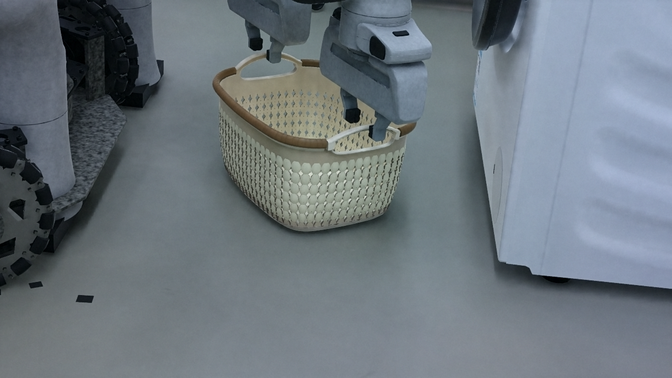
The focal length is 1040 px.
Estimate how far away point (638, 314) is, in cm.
133.5
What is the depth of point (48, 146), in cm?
132.6
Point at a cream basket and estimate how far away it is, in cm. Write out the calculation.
Location: (293, 175)
Edge pixels: (212, 86), (391, 200)
Size in the image = sqrt((391 - 212)^2 + (200 - 86)^2) = 212 px
Physical size: about 30.3 cm
Depth = focal length * physical size / size in the image = 1040 * 30.3 / 212 = 148.6 cm
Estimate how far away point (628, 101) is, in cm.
124.4
